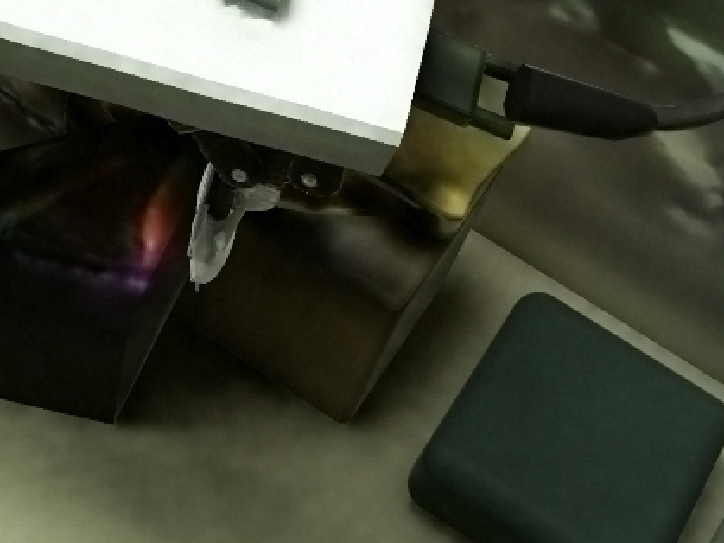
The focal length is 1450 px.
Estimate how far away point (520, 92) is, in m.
0.251
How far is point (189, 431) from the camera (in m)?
0.505
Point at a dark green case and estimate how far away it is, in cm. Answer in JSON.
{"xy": [555, 407], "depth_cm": 48.8}
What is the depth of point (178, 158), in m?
0.416
